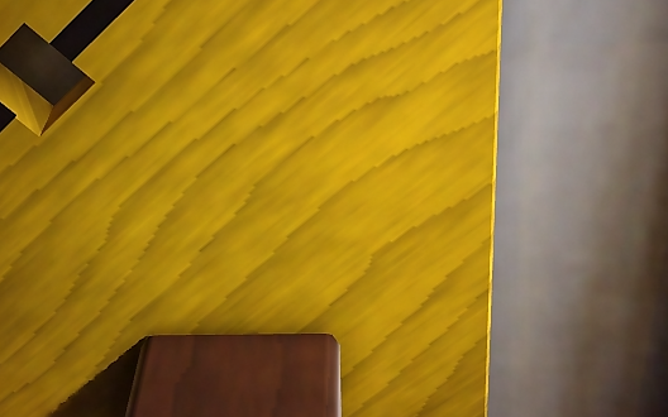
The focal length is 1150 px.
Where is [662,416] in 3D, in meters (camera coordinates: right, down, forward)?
(0.045, 0.028, 0.159)

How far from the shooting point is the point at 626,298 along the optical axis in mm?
147

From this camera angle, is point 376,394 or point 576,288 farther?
point 576,288

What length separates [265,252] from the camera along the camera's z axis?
11.2 cm

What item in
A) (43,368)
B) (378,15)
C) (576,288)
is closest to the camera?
(378,15)

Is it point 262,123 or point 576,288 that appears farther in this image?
point 576,288

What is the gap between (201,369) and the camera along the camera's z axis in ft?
0.365

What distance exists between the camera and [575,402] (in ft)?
0.516

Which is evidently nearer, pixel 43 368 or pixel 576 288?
pixel 43 368

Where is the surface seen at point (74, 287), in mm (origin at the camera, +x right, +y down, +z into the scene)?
(-26, 8, 114)

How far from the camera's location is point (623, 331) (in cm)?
15.0

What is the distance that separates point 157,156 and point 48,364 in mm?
28

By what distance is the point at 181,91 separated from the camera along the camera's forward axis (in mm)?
102

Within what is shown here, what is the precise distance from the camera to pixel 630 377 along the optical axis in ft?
0.507

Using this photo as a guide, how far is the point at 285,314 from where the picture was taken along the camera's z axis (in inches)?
4.57

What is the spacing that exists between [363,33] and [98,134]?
2.6cm

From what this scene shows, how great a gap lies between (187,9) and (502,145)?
0.049 metres

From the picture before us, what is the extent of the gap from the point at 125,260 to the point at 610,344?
0.228 ft

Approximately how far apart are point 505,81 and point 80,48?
5.0cm

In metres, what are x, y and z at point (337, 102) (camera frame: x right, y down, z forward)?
(0.000, -0.009, 0.103)

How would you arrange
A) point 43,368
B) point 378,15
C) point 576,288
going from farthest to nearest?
point 576,288 > point 43,368 > point 378,15

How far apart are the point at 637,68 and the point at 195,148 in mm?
52

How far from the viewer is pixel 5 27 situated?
9.9 cm
